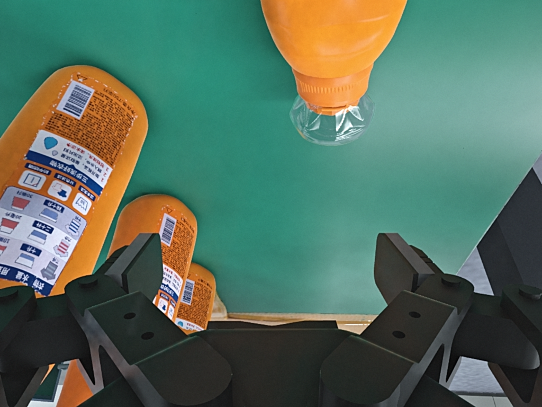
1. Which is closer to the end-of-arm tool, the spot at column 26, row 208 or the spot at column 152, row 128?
I'd say the spot at column 26, row 208.
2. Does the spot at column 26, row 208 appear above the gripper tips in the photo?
Yes.
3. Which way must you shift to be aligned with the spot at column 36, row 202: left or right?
From what I can see, left.
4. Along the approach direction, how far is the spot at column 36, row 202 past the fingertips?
Roughly 7.3 centimetres ahead of the tips.
